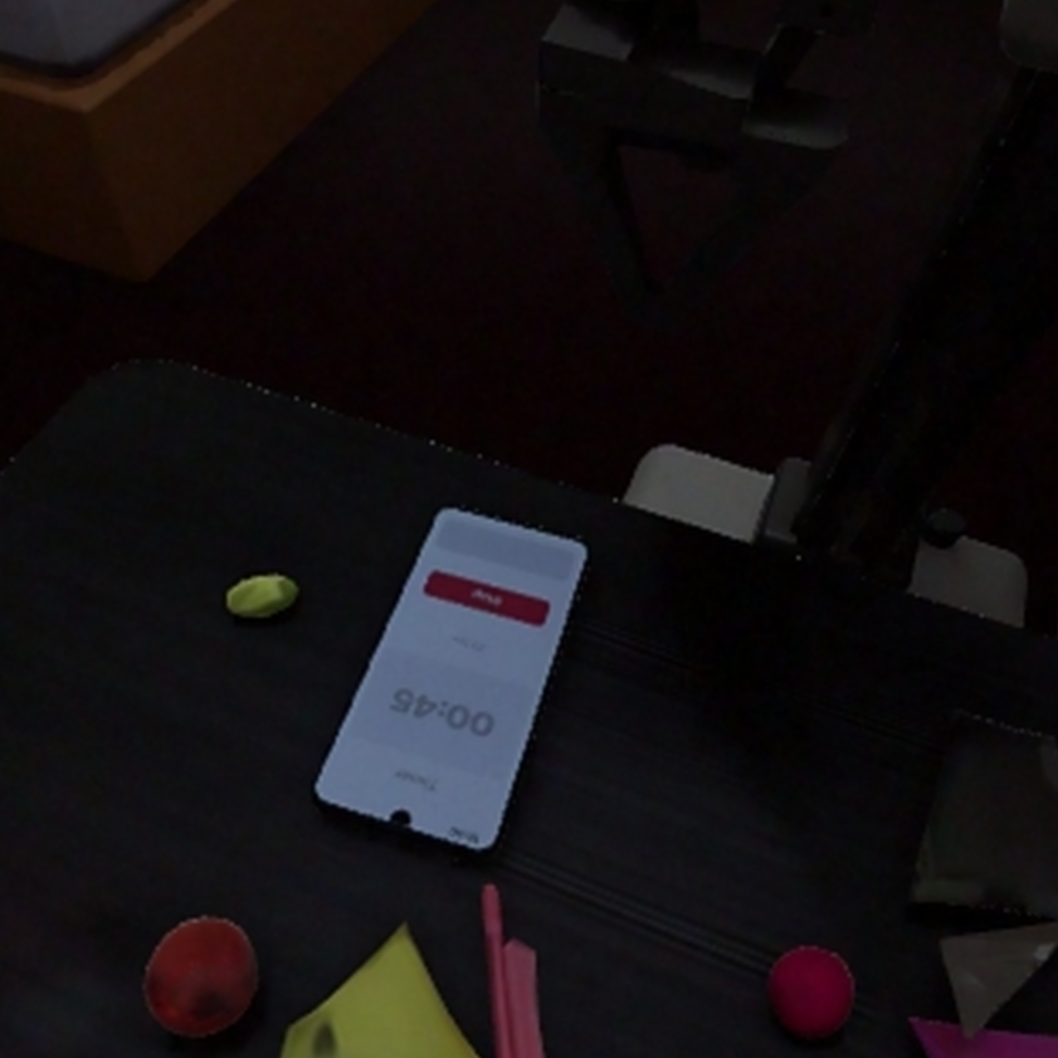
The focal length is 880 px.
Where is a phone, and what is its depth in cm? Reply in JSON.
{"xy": [439, 707], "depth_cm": 32.6}
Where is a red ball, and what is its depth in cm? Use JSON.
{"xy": [215, 985], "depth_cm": 25.5}
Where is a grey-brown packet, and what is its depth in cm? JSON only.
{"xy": [998, 778], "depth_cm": 30.5}
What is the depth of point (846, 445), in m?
0.786
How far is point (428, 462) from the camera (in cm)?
40.4
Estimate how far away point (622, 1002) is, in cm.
28.1
